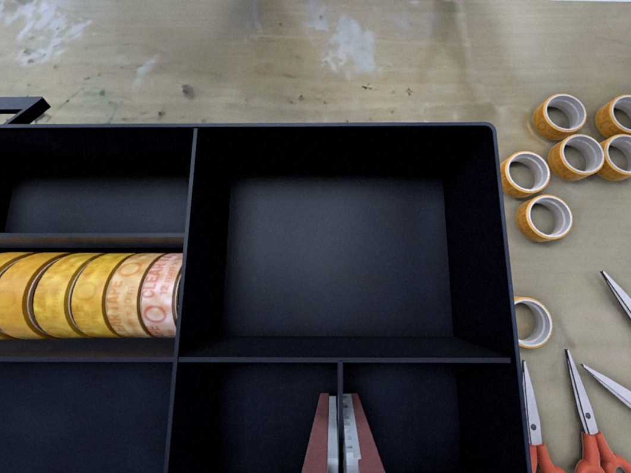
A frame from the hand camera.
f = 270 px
what is distance between the orange tape roll at (524, 219) and the orange scissors at (610, 465)
Use centimetres. Roughly is fine. Digits only.

17

camera to the orange tape roll at (524, 219) distance pls
Use centimetres. Roughly is fine. Digits only.

19

Which sits closer to the camera, the orange scissors at (610, 465) or the surface at (184, 71), in this frame?

orange scissors at (610, 465)

depth of the surface at (212, 364)
Use centimetres. Roughly is fine. Digits only.

12

